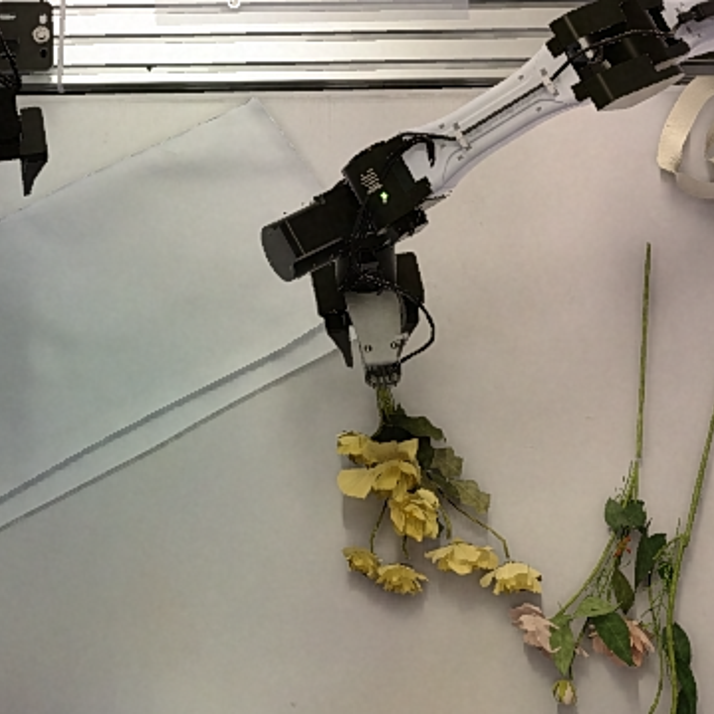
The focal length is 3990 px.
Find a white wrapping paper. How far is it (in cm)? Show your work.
Position in the image: (22, 385)
Edge pixels: (22, 208), (150, 448)
Apparent span = sqrt((150 - 22)^2 + (448 - 208)^2) = 272 px
Physical span ≈ 26.8 cm
Distance from the camera = focal length * physical span / apparent span = 3990 * 26.8 / 272 = 393.1 cm
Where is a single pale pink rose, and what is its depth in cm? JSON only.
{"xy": [675, 645], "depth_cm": 386.1}
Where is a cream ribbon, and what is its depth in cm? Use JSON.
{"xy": [673, 125], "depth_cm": 393.8}
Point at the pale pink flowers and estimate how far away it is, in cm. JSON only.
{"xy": [625, 647], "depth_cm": 381.1}
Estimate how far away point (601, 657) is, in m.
3.86
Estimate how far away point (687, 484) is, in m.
3.89
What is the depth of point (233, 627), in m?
3.86
